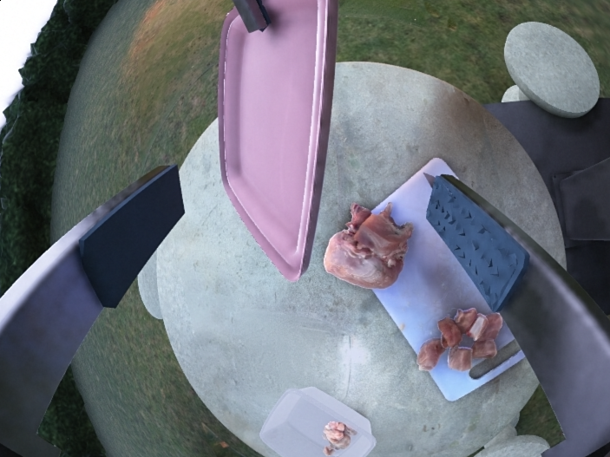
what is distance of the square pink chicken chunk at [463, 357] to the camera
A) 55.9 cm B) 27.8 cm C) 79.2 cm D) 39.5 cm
B
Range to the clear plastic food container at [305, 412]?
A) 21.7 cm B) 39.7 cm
B
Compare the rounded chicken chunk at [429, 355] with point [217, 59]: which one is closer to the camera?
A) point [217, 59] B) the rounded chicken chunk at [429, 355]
B
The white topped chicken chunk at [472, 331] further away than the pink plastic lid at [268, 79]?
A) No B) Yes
B
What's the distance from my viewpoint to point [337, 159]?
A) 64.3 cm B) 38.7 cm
B
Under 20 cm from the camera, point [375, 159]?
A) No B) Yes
A
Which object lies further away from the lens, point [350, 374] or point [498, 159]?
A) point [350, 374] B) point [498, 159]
A
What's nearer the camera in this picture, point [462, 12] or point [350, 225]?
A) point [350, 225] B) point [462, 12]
A
